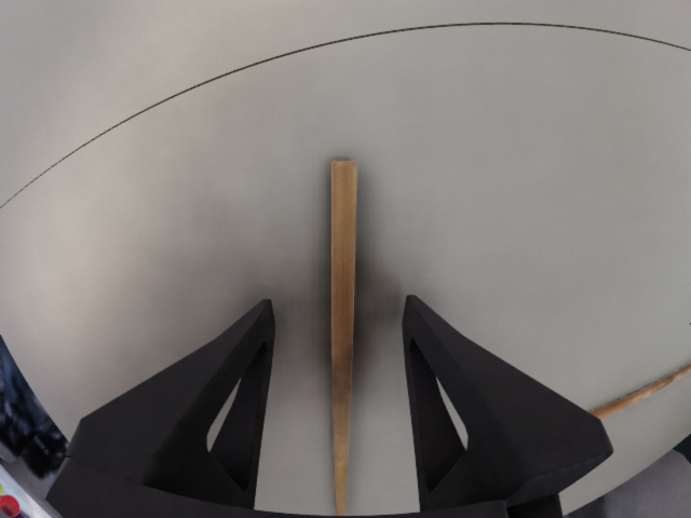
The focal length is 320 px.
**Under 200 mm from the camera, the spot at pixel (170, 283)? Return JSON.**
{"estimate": true}

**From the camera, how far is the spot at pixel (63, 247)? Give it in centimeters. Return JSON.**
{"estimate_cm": 11.0}

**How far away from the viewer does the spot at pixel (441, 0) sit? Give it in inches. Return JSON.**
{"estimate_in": 3.3}

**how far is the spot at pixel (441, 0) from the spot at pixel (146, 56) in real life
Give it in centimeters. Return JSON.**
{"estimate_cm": 10.8}

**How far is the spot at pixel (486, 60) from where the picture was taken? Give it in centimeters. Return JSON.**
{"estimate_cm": 9.0}

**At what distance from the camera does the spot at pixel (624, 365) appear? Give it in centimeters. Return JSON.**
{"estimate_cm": 13.5}

